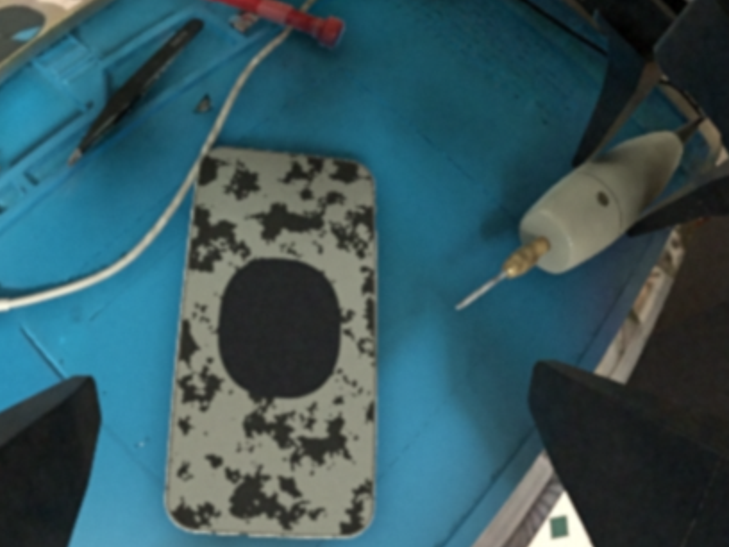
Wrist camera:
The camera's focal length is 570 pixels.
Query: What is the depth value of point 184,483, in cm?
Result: Around 17.1 cm.
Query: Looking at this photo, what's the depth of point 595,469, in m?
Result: Maybe 0.090 m.
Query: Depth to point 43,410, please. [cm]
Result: 7.6 cm.
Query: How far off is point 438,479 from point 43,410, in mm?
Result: I'd say 159 mm.
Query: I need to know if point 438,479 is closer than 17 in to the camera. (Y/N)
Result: Y
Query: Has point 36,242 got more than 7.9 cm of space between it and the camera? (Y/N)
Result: Y
